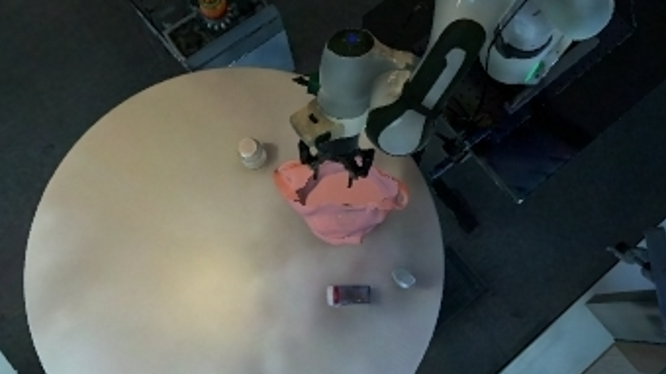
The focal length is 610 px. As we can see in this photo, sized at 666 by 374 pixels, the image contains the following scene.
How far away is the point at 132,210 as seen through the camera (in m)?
1.391

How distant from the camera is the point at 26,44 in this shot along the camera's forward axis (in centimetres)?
264.6

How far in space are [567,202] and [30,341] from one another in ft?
7.070

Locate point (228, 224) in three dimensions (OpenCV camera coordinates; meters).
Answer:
(-0.230, 0.084, 1.377)

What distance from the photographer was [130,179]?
140.6cm

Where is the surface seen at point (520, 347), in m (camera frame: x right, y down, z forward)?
(0.732, 0.630, 2.293)

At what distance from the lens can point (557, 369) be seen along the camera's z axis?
2.258 metres

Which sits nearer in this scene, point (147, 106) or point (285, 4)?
point (147, 106)

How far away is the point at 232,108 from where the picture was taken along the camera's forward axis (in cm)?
142.9

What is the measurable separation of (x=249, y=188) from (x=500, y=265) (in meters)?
1.332

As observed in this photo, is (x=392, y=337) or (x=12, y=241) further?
(x=12, y=241)

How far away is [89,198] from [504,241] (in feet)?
5.190

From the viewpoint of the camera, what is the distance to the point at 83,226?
1389 mm

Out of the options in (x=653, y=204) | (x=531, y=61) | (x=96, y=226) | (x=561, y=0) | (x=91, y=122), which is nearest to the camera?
(x=561, y=0)

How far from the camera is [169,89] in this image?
4.738 feet

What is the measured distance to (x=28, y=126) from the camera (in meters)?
2.571

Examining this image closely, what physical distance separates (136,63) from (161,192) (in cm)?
138.4
